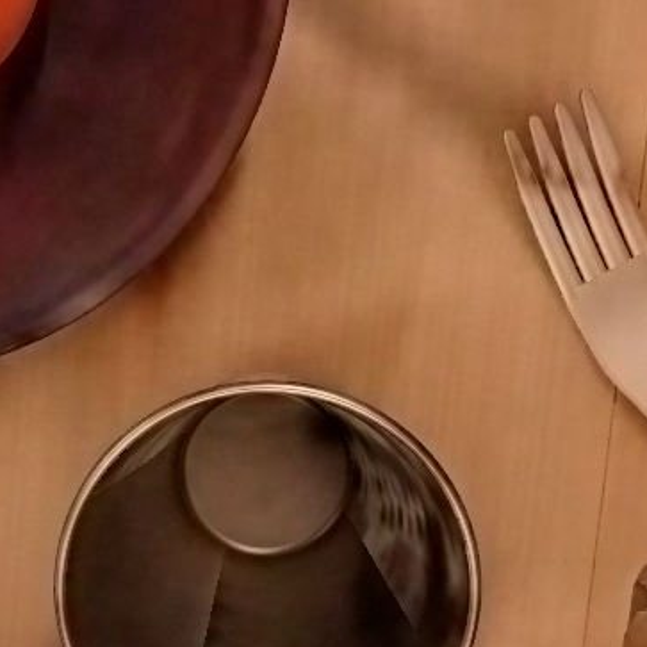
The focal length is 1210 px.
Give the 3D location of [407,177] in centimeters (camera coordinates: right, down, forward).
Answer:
(1.9, -3.3, 27.2)

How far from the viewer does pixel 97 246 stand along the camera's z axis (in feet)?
0.767

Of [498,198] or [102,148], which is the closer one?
[102,148]

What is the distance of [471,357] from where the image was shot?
0.279 metres

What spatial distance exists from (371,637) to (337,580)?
2.6 centimetres

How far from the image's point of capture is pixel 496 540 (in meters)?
0.285

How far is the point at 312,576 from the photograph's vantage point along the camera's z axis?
26.7cm

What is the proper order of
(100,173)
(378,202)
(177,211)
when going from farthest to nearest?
(378,202) → (100,173) → (177,211)

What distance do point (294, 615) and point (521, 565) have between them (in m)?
0.061

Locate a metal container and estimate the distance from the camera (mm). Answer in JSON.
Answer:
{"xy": [275, 537], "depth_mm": 279}

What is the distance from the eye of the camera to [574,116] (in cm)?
27.2

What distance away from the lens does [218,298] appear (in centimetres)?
27.4

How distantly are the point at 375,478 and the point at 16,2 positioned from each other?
0.397ft

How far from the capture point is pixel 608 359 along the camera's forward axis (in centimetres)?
27.6

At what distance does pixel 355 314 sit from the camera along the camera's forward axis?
27.6 cm

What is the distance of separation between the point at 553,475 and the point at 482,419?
21 millimetres

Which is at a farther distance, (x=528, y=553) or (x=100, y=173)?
(x=528, y=553)

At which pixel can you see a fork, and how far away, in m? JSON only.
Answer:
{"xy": [614, 321], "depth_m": 0.276}

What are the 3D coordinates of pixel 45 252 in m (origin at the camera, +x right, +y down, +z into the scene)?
(-0.056, -0.014, 0.242)
